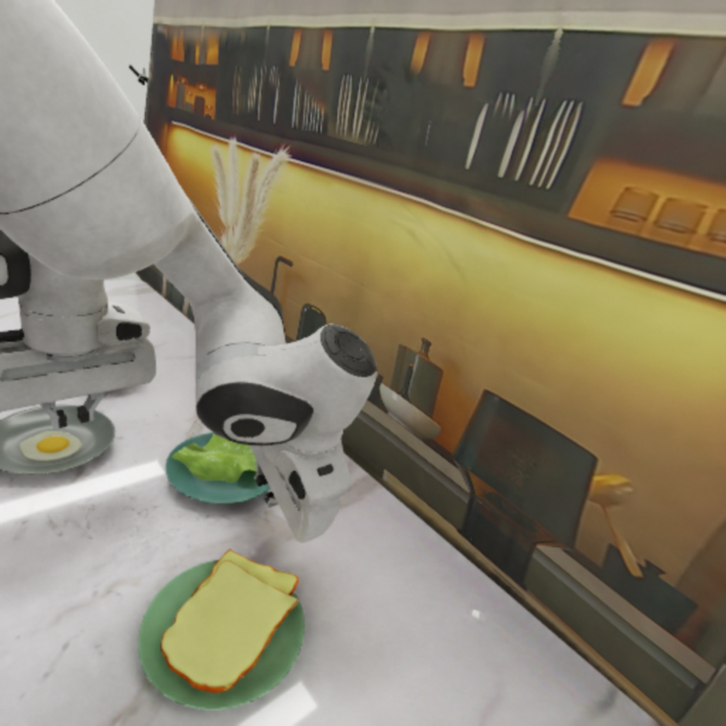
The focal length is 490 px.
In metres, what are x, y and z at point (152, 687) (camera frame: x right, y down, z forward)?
(-0.214, 0.329, 0.497)

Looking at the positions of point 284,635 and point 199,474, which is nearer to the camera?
point 284,635

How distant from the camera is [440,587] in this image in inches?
26.82

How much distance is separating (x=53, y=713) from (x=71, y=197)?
48.0cm

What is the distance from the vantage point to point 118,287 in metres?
1.405

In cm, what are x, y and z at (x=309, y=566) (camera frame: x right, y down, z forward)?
(-7.3, 27.8, 66.9)

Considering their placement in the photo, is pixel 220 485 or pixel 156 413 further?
pixel 156 413

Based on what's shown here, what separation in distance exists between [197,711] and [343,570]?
241 millimetres

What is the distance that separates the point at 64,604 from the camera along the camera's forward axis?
55.4cm

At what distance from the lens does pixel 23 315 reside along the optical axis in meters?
0.532

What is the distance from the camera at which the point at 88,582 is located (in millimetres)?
584

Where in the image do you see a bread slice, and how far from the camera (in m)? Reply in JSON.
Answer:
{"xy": [214, 657], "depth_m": 0.510}

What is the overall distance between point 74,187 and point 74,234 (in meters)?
0.029

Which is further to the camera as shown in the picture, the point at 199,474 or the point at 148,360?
the point at 199,474

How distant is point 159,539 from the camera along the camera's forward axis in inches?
25.94

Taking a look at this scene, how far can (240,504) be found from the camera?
74.6 centimetres

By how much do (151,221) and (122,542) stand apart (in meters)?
0.500

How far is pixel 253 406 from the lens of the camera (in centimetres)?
45.2
